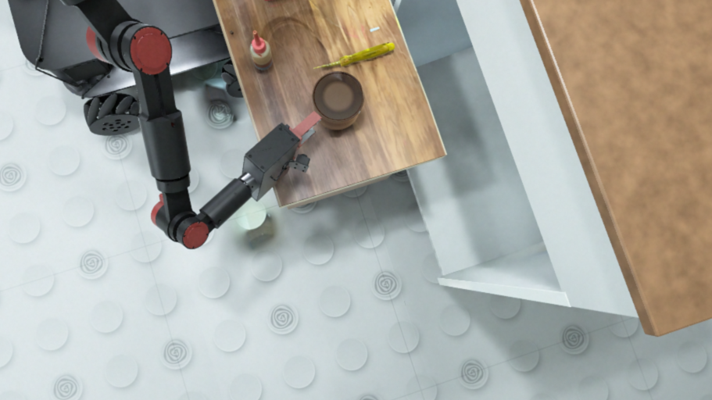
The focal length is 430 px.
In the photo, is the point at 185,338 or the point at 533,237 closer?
the point at 185,338

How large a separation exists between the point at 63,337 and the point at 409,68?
1.202 meters

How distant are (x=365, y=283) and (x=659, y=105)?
2.942 ft

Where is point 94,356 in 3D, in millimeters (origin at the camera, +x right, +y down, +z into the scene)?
(-763, 458, 1187)

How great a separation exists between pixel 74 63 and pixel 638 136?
112.2cm

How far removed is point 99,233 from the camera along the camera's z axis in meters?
1.237

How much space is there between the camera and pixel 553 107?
60.0cm

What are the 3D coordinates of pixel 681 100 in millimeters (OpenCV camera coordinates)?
(390, -119, 570)

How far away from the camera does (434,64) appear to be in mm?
1415

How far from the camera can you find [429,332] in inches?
51.69

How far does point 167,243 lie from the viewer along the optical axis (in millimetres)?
1258

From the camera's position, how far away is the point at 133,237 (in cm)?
124.8

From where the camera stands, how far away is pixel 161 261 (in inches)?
49.13

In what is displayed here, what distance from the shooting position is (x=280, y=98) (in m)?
0.883

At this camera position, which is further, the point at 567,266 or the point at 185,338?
the point at 185,338

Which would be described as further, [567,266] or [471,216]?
[471,216]

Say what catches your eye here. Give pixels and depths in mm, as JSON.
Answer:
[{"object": "yellow handled screwdriver", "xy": [356, 57], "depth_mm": 896}]

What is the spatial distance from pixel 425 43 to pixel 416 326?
2.690 ft
